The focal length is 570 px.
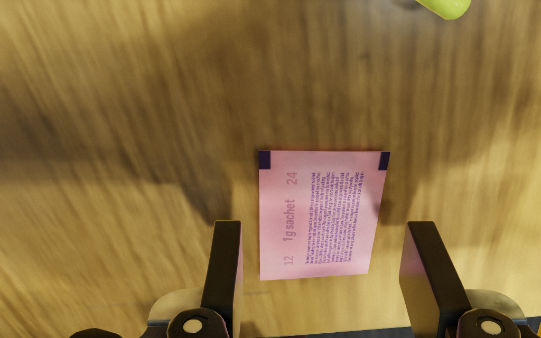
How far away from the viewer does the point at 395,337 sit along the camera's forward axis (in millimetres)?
1661

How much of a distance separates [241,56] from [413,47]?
0.130ft

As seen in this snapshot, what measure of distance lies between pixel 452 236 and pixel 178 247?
0.085 meters

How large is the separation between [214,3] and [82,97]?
42mm

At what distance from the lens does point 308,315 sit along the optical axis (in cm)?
20.4

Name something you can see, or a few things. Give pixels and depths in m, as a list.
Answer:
- pink rectangle (308, 236): 0.171 m

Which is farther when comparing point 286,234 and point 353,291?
point 353,291

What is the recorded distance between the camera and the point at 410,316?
149 mm

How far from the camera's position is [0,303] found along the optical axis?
0.198 metres

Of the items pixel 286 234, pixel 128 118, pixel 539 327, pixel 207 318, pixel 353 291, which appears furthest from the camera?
pixel 539 327

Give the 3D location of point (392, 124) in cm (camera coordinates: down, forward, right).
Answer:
(-1.1, 14.6, 3.1)

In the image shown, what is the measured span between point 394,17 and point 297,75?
0.084 ft

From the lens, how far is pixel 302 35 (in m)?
0.129

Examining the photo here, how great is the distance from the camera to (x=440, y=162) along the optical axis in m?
0.155

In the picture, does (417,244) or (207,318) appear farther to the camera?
(417,244)

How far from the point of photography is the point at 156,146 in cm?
15.1

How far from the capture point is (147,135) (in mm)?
148

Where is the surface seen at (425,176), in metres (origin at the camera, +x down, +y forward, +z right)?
(0.002, 0.159, 0.043)
